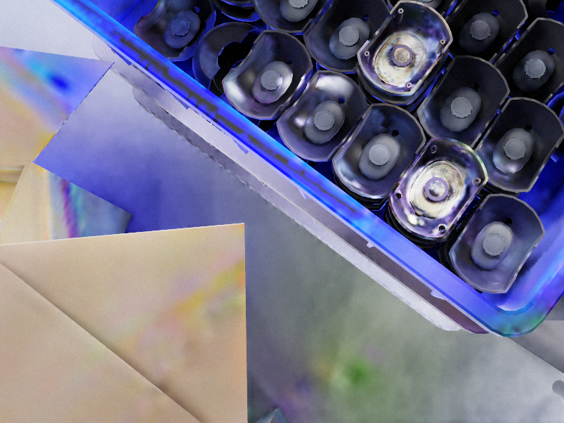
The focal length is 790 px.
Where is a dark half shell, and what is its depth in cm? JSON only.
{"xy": [389, 160], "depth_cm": 70.8}
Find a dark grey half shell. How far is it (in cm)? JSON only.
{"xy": [475, 255], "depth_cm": 69.1}
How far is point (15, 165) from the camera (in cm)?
76.9
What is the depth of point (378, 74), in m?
0.697
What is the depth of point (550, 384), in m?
1.133
